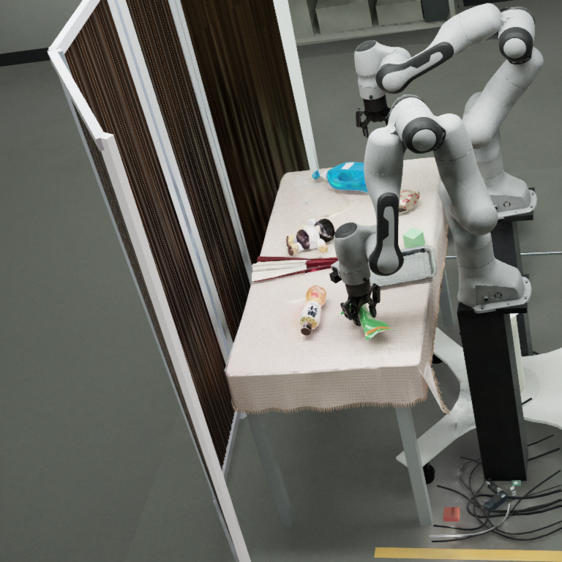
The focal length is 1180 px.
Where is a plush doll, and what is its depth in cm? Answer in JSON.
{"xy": [306, 240], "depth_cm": 402.8}
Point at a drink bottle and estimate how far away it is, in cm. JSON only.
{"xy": [314, 296], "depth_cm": 373.1}
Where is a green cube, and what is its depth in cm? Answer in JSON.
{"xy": [413, 235], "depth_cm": 390.3}
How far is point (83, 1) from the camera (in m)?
3.409
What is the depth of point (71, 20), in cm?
330.0
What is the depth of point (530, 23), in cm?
358.2
